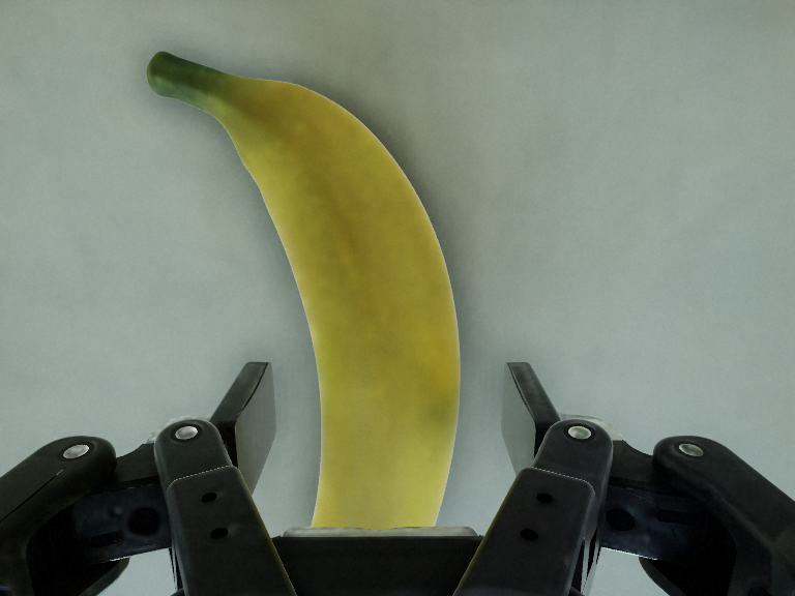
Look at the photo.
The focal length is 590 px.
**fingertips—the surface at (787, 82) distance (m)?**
approx 0.136 metres

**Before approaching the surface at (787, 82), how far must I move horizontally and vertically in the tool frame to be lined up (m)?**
Move the gripper 0.108 metres to the right and 0.082 metres up.

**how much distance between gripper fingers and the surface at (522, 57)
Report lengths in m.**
It measures 0.096 metres.

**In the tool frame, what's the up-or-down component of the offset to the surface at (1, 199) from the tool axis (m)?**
Go 0.050 metres up.

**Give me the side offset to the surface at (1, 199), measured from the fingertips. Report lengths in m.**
0.110 metres to the left, approximately.

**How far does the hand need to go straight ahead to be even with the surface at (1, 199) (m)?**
0.016 metres in the pointing direction.

